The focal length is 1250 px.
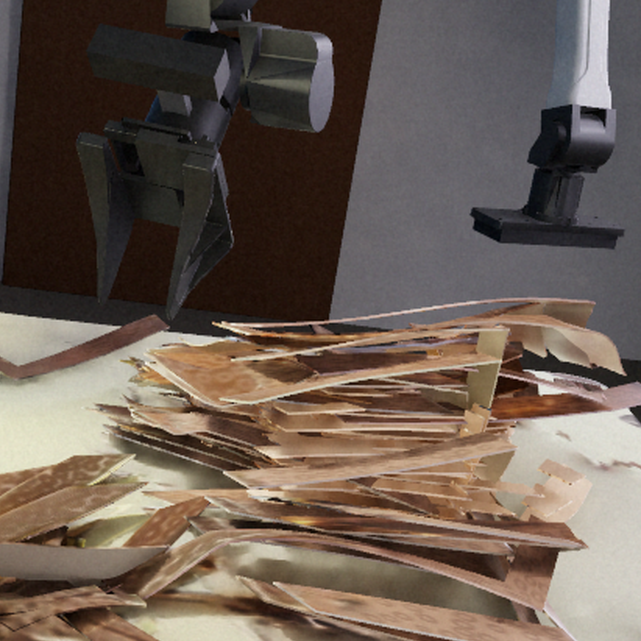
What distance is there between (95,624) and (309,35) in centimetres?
51.6

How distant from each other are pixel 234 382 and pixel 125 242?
0.338 meters

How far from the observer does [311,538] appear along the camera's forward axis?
577mm

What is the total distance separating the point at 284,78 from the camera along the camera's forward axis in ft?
3.010

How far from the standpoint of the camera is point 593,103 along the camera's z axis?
149.9cm

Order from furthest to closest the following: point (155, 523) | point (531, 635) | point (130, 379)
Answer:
point (130, 379) → point (155, 523) → point (531, 635)

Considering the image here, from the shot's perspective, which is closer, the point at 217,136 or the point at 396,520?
the point at 396,520

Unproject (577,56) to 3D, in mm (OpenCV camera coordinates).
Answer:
(306, -312, 1493)

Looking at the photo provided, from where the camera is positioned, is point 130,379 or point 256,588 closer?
point 256,588

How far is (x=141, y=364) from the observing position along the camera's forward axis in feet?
2.602

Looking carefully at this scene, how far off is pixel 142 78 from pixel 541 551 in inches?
17.34

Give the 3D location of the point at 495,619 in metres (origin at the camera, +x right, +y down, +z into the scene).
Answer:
(0.080, 0.137, 0.561)

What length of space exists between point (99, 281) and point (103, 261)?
0.051 ft

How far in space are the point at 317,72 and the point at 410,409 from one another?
35.0cm

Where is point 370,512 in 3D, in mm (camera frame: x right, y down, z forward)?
(24, 91, 587)

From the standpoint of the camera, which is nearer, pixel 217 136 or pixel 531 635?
pixel 531 635

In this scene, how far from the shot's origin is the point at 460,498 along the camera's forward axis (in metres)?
0.650

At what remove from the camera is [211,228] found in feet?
3.043

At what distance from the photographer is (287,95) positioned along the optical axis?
91.8 centimetres

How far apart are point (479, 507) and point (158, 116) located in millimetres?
405

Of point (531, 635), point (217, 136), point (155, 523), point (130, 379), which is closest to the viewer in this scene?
point (531, 635)

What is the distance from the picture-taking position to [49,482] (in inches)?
25.63

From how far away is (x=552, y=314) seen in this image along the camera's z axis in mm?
675
